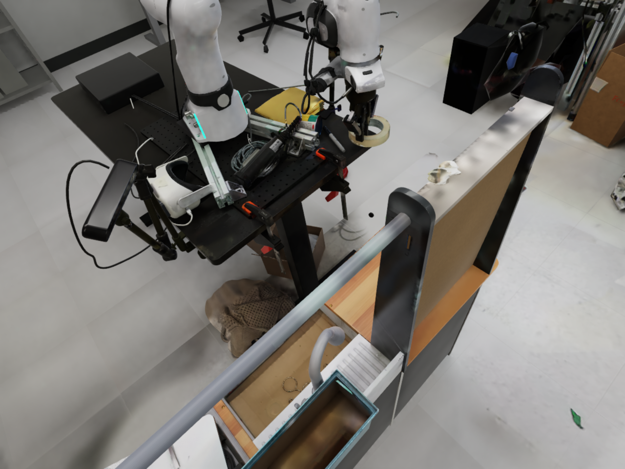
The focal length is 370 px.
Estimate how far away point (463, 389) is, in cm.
130.4
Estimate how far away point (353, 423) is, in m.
0.665
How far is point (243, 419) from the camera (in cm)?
86.9
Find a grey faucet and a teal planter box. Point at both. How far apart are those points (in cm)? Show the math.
Grey faucet: pixel (333, 337), depth ≈ 69.7 cm
Teal planter box: pixel (310, 440), depth ≈ 65.8 cm
Offset in the image plane ≈ 17.7 cm
Depth offset = 69.7 - 65.8 = 3.9 cm
Straight-line distance = √(offset in the image plane² + depth offset²) = √(17.7² + 3.9²) = 18.1 cm
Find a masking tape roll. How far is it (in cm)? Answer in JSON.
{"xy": [383, 123], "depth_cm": 101.8}
